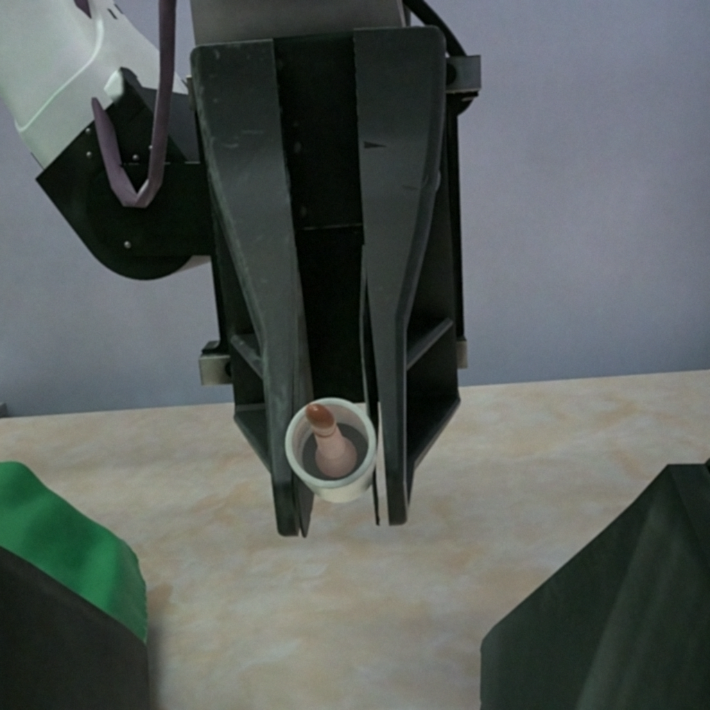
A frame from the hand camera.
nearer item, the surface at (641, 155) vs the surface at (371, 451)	The surface at (371, 451).
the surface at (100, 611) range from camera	7.8 cm.
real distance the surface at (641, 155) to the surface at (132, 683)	71.2 cm.
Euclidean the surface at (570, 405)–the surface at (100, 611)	56.3 cm.
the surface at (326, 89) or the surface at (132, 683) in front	The surface at (132, 683).
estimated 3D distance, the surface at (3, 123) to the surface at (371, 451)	68.7 cm.
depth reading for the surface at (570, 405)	60.5 cm.
